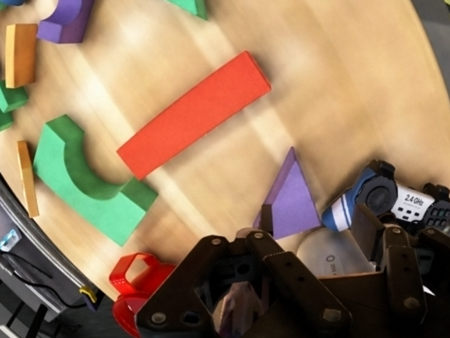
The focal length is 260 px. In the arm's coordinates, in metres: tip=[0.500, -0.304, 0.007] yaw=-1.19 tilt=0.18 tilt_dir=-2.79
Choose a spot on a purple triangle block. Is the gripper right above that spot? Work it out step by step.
Purple triangle block: pixel (300, 203)
Spot straight below the gripper: (300, 173)
Error right in the picture ≈ 0.002 m
Error up in the picture ≈ -0.031 m
Picture right, in the arm's axes = (cos(yaw), sin(yaw)) = (cos(-1.19), sin(-1.19)) = (0.372, -0.928)
Picture up, in the arm's axes = (-sin(yaw), cos(yaw)) = (0.928, 0.372)
Move = error right × picture right + error up × picture up = 0.002 × (0.372, -0.928) + (-0.031) × (0.928, 0.372) = (-0.028, -0.013) m
New position = tip + move = (0.500, -0.304) + (-0.028, -0.013) = (0.472, -0.317) m
Length of the move = √((-0.028)² + (-0.013)²) = 0.031 m
Lined up (within 0.02 m)? 0.031 ≥ 0.02, so no
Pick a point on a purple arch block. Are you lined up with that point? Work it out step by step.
Purple arch block: pixel (71, 27)
Spot straight below the gripper: (300, 173)
Error right in the picture ≈ -0.219 m
Error up in the picture ≈ 0.142 m
Picture right, in the arm's axes = (cos(yaw), sin(yaw)) = (cos(-1.19), sin(-1.19)) = (0.372, -0.928)
Picture up, in the arm's axes = (-sin(yaw), cos(yaw)) = (0.928, 0.372)
Move = error right × picture right + error up × picture up = -0.219 × (0.372, -0.928) + 0.142 × (0.928, 0.372) = (0.050, 0.256) m
New position = tip + move = (0.500, -0.304) + (0.050, 0.256) = (0.550, -0.048) m
Length of the move = √(0.050² + 0.256²) = 0.261 m
Lined up (within 0.02 m)? 0.261 ≥ 0.02, so no
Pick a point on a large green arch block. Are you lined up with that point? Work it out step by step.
Large green arch block: pixel (121, 212)
Spot straight below the gripper: (300, 173)
Error right in the picture ≈ -0.181 m
Error up in the picture ≈ -0.051 m
Picture right, in the arm's axes = (cos(yaw), sin(yaw)) = (cos(-1.19), sin(-1.19)) = (0.372, -0.928)
Picture up, in the arm's axes = (-sin(yaw), cos(yaw)) = (0.928, 0.372)
Move = error right × picture right + error up × picture up = -0.181 × (0.372, -0.928) + (-0.051) × (0.928, 0.372) = (-0.115, 0.149) m
New position = tip + move = (0.500, -0.304) + (-0.115, 0.149) = (0.385, -0.155) m
Length of the move = √((-0.115)² + 0.149²) = 0.188 m
Lined up (within 0.02 m)? 0.188 ≥ 0.02, so no
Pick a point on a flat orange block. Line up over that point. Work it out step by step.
Flat orange block: pixel (20, 51)
Spot straight below the gripper: (300, 173)
Error right in the picture ≈ -0.306 m
Error up in the picture ≈ 0.135 m
Picture right, in the arm's axes = (cos(yaw), sin(yaw)) = (cos(-1.19), sin(-1.19)) = (0.372, -0.928)
Picture up, in the arm's axes = (-sin(yaw), cos(yaw)) = (0.928, 0.372)
Move = error right × picture right + error up × picture up = -0.306 × (0.372, -0.928) + 0.135 × (0.928, 0.372) = (0.011, 0.334) m
New position = tip + move = (0.500, -0.304) + (0.011, 0.334) = (0.511, 0.030) m
Length of the move = √(0.011² + 0.334²) = 0.334 m
Lined up to begin with (within 0.02 m)? 0.334 ≥ 0.02, so no
